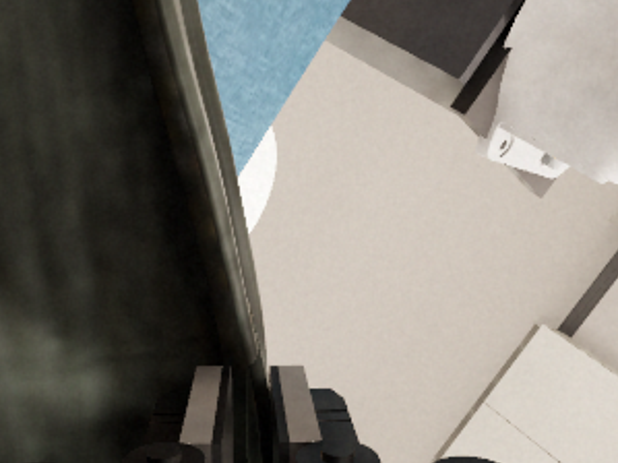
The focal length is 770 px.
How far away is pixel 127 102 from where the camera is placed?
0.434 feet

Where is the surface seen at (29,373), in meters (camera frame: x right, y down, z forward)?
(-0.055, 0.028, 0.149)

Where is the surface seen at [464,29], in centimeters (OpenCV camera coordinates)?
(9.4, -12.2, 49.0)

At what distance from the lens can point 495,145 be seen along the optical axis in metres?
0.532

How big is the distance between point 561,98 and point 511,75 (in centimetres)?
3.3

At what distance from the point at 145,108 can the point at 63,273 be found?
3.5 cm

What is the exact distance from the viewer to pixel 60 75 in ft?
0.417

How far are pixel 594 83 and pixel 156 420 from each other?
15.73 inches

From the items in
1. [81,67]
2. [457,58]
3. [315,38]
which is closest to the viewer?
[81,67]

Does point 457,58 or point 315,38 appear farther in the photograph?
point 457,58

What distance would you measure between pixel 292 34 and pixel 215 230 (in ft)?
0.786

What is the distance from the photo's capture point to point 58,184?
0.135m

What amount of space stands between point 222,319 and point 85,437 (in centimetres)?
4.3

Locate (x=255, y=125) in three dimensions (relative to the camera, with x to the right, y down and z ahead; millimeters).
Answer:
(-26, -50, 369)

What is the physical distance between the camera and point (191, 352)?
0.153 m

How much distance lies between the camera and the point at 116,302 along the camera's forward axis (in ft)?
0.480

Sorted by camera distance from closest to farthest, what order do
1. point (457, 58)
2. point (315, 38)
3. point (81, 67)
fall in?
point (81, 67) < point (315, 38) < point (457, 58)

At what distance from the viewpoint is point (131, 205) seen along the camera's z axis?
0.140m

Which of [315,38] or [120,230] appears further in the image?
[315,38]

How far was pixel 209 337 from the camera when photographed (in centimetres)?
15.2

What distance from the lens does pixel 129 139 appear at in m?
0.135

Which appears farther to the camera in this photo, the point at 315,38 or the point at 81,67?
the point at 315,38

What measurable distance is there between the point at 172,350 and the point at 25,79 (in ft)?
0.191
